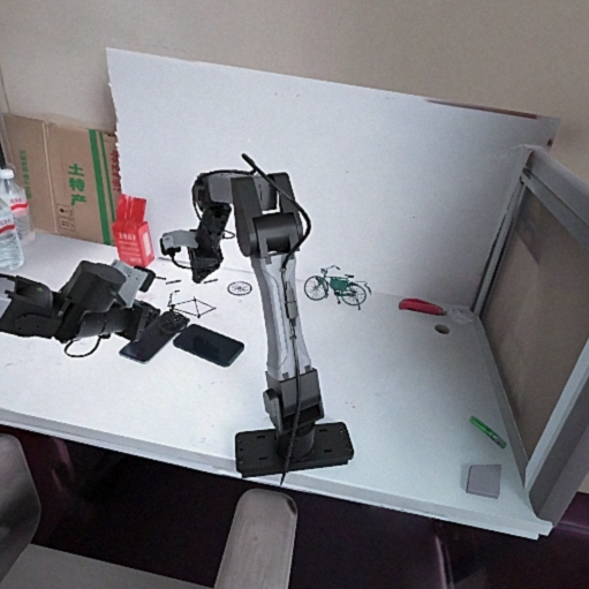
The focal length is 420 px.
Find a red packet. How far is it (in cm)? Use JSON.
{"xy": [127, 235], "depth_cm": 117.8}
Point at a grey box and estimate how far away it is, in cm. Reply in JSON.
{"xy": [484, 476], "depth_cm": 71.2}
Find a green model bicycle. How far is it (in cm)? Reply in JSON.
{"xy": [339, 285], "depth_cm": 110.9}
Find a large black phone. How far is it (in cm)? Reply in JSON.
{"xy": [191, 337], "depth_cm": 96.0}
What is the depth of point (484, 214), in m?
1.04
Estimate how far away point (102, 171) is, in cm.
122.4
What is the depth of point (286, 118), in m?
1.02
